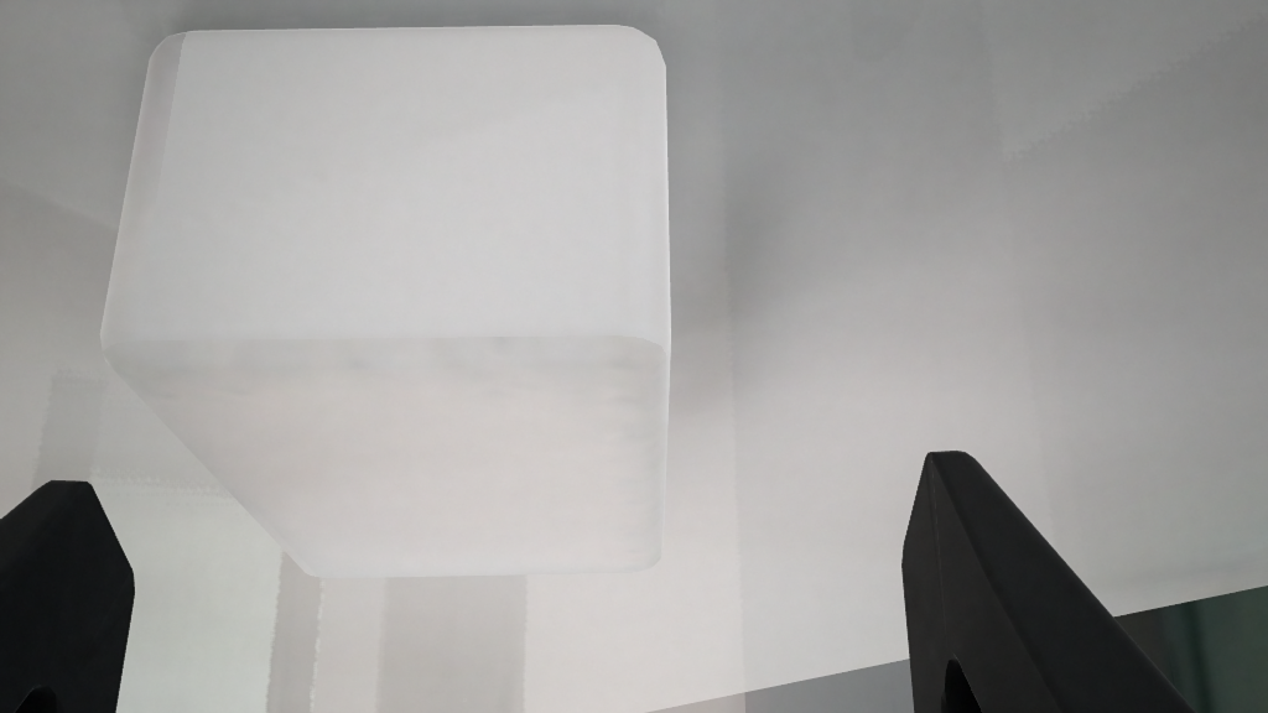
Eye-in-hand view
<question>I'm curious how wide the small white charger cube at pixel (315,208) is. (in cm)</question>
<answer>3.2 cm</answer>
<question>Estimate the distance from the camera to the small white charger cube at pixel (315,208). (in cm)</question>
<answer>7.2 cm</answer>
